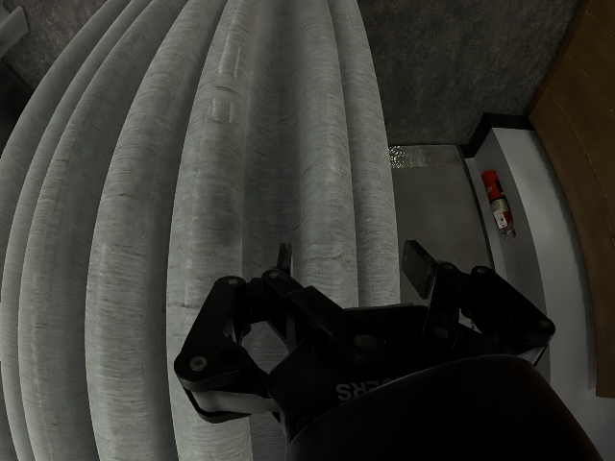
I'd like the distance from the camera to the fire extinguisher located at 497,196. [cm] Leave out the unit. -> 153.8
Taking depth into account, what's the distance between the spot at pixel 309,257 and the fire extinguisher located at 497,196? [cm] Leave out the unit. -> 188.7
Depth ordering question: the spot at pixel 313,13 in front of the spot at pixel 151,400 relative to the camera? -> Nope.
